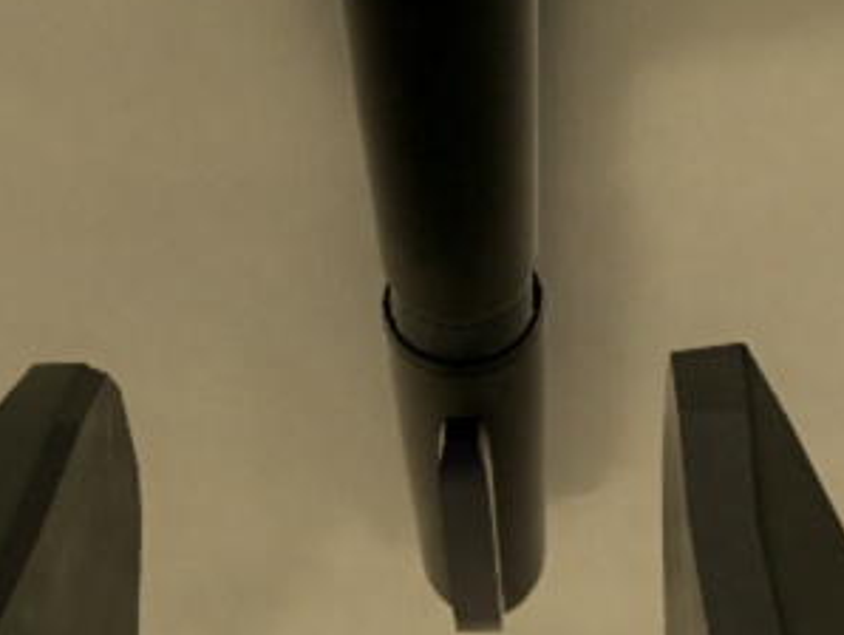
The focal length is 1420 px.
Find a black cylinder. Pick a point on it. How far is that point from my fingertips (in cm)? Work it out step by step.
Where the fingertips would meet: pixel (416, 516), depth ≈ 8.8 cm
Black cylinder: pixel (480, 418), depth ≈ 10.2 cm
Ahead = object depth - fingertip depth = 10.2 - 8.8 = 1.4 cm
Right of the fingertips ≈ 0.3 cm
Down from the fingertips ≈ -0.4 cm
Distance = √(ahead² + right² + down²) = √(1.4² + 0.3² + (-0.4)²) = 1.5 cm
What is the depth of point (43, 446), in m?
0.074
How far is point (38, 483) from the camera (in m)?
0.071
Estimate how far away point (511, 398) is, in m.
0.101
